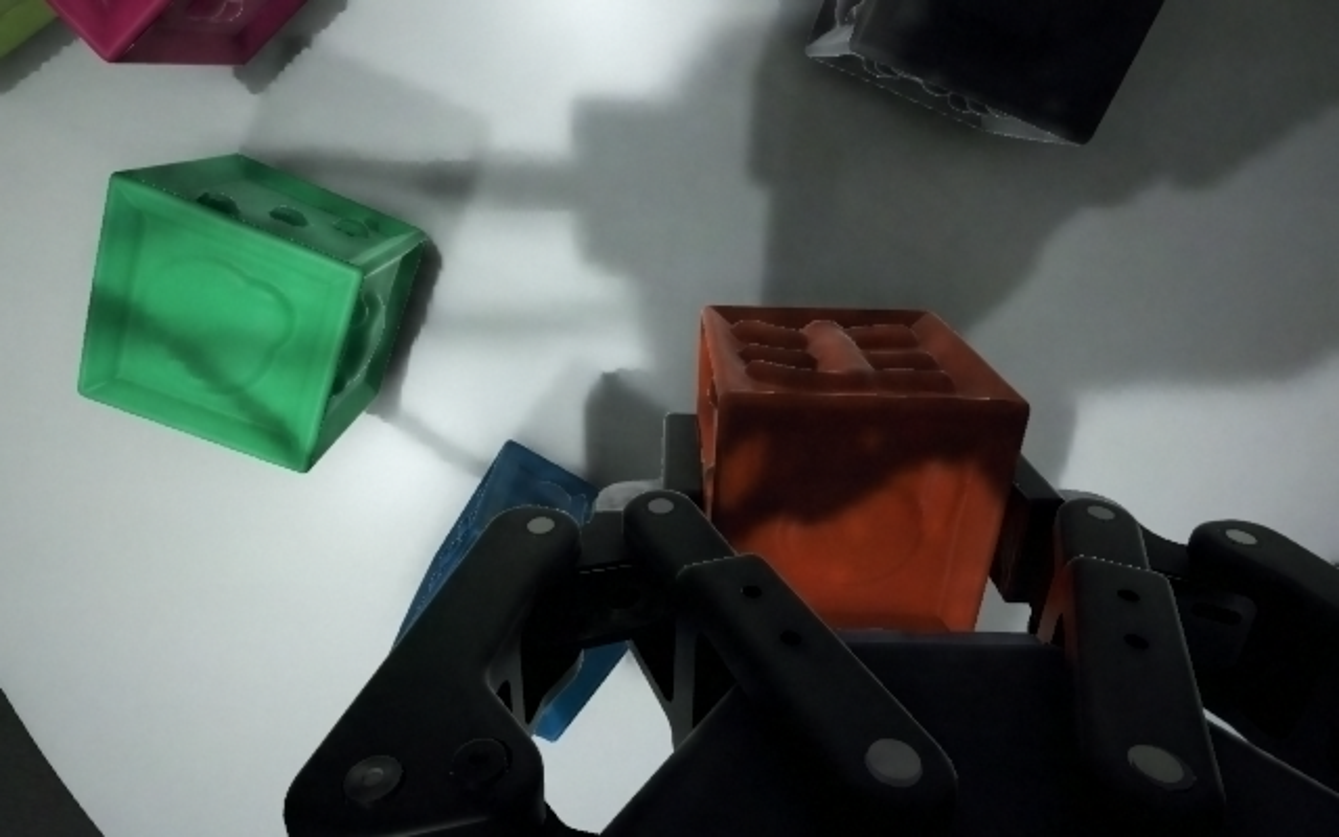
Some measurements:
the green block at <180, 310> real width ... 0.074 meters
